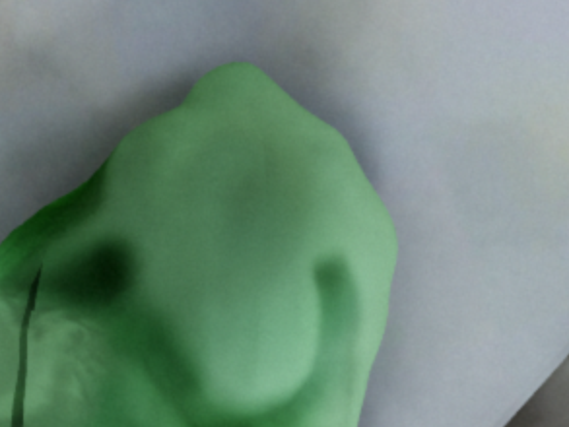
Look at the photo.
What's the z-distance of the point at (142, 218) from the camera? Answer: 18.7 cm
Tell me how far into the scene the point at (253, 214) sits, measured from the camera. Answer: 19.1 cm
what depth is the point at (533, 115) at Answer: 25.2 cm
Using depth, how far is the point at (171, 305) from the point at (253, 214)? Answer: 2.6 cm
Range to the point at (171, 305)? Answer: 18.8 cm
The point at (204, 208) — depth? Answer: 18.7 cm
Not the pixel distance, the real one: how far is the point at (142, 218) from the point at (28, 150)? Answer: 6.7 cm
